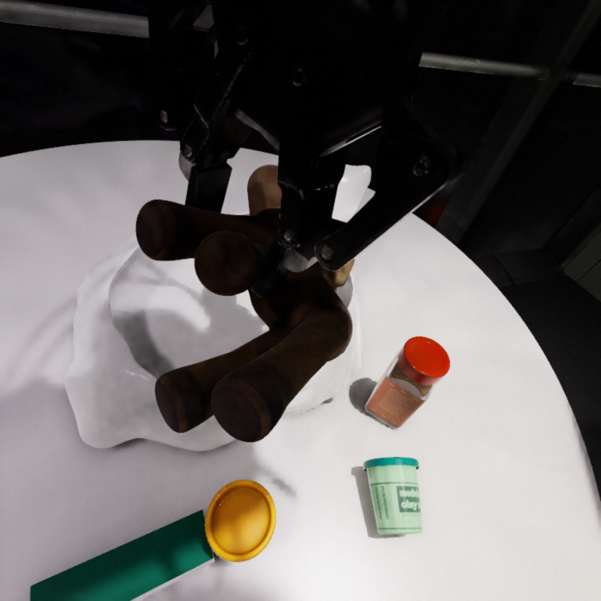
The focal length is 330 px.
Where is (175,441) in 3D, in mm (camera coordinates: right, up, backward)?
(-114, -129, -301)

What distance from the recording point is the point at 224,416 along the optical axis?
0.425 feet

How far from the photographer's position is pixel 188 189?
6.59 inches

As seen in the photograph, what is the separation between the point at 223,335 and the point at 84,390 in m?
0.152

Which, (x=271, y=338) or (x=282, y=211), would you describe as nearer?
(x=282, y=211)

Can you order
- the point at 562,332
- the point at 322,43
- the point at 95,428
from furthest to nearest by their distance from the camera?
1. the point at 562,332
2. the point at 95,428
3. the point at 322,43

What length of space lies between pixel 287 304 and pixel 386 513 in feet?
0.687

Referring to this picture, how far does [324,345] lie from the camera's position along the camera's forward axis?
170 mm

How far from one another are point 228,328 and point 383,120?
1.123 feet

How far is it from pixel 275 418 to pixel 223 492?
16.2 cm

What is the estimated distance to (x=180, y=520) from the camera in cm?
25.1

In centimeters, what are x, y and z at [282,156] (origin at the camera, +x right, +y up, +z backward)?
(-0.7, 5.2, -12.0)

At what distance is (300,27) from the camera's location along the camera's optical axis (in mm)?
104

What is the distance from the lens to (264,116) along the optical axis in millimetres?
124

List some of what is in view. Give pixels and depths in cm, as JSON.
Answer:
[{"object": "green lid play dough container", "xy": [394, 514], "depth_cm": 27.3}, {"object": "red lid spice jar", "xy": [407, 395], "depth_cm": 31.5}, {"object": "brown plush toy", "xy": [277, 355], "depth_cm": 14.7}]

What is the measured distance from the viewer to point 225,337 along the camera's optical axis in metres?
0.401

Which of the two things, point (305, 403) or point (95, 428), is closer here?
point (95, 428)

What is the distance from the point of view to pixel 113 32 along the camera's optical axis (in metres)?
0.640
